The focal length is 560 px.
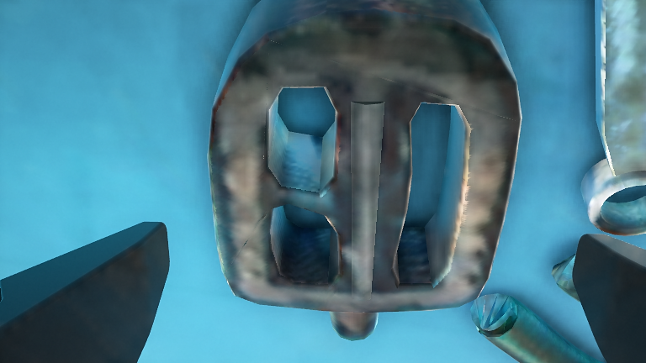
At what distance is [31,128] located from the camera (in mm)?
134

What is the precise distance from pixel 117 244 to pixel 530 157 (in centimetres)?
9.5

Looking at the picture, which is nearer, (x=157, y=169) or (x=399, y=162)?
(x=399, y=162)

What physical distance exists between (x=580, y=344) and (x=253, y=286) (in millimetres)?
120

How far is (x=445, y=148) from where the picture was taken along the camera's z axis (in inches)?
5.23

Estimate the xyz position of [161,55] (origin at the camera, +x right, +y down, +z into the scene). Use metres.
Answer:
(-0.034, -0.027, 0.118)

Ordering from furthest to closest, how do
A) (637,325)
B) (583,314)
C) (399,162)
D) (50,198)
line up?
1. (583,314)
2. (50,198)
3. (399,162)
4. (637,325)

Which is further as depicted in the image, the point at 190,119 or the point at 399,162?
the point at 190,119

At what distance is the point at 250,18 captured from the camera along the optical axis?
0.347ft

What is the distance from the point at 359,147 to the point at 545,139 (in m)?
0.051

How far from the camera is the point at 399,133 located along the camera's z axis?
0.104m

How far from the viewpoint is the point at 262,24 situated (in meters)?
0.097

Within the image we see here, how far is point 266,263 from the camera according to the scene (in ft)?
0.435

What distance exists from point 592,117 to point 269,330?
0.399 ft

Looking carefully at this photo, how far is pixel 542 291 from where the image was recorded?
0.557 feet

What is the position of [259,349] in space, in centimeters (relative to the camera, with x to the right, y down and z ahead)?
(-2.3, 6.0, 20.0)

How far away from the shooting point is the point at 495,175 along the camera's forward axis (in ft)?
0.363

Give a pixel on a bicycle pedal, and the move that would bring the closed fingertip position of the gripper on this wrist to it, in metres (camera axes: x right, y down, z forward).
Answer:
(382, 66), offset (0.001, -0.034, -0.015)
